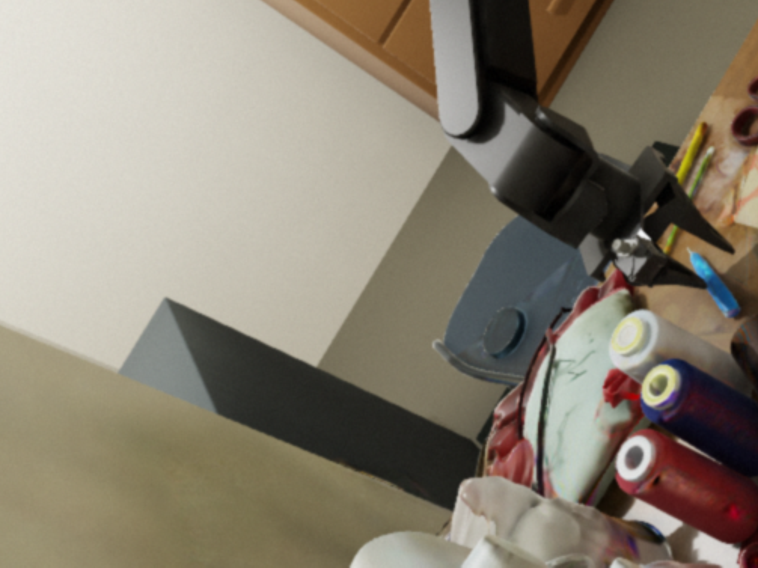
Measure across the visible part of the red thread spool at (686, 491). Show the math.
Physical size ≈ 4.5 cm
Endpoints: (673, 516), (705, 456)
Apparent size = √((705 − 673)² + (516 − 456)²) = 68 px
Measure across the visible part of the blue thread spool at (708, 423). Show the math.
Physical size ≈ 4.9 cm
Endpoints: (695, 448), (730, 386)
Apparent size = √((730 − 695)² + (448 − 386)²) = 71 px
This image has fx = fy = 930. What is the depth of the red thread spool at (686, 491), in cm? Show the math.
Depth = focal length × physical size / apparent size = 930 × 4.5 / 68 = 61.5 cm
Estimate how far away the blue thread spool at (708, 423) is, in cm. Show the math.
Depth = focal length × physical size / apparent size = 930 × 4.9 / 71 = 64.2 cm
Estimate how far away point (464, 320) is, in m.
1.21
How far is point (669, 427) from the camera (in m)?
0.61
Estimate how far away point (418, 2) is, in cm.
244.2
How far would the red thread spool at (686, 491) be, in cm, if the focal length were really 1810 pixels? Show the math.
Depth = focal length × physical size / apparent size = 1810 × 4.5 / 68 = 119.8 cm
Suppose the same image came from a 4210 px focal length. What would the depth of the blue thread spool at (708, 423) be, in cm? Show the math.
Depth = focal length × physical size / apparent size = 4210 × 4.9 / 71 = 290.5 cm
